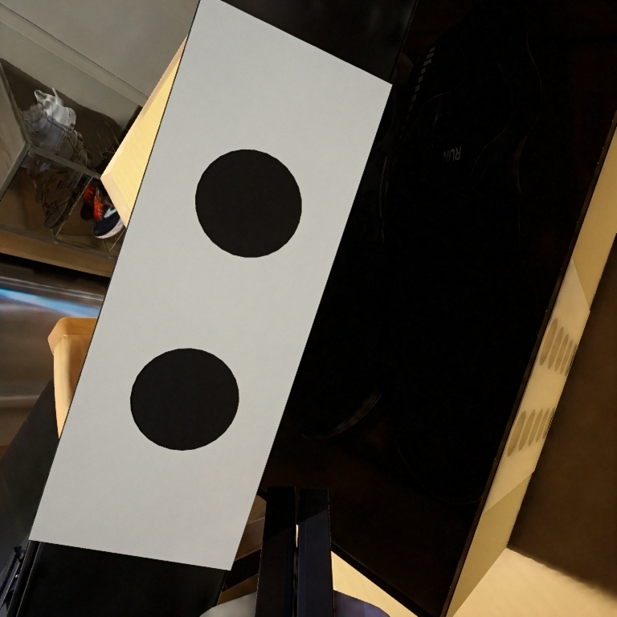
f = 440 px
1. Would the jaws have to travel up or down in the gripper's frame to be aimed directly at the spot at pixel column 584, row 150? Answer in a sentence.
To aim directly at the spot at pixel column 584, row 150, the end effector must shift, in its own frame, up.
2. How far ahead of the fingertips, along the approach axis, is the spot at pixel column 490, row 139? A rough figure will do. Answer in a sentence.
The approach depth from the fingertips to the spot at pixel column 490, row 139 is about 7in.
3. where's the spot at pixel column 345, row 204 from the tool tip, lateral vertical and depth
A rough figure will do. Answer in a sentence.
Seen from the gripper's frame, the fingertips reach the spot at pixel column 345, row 204 by moving 0in to the right, 3in up and 0in forward.
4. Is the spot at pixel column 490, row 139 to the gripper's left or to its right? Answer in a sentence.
In the photo, the spot at pixel column 490, row 139 is found to the right of the gripper.
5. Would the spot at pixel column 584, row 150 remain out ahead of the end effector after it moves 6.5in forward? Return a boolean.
True
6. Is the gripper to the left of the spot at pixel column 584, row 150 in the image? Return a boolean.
True
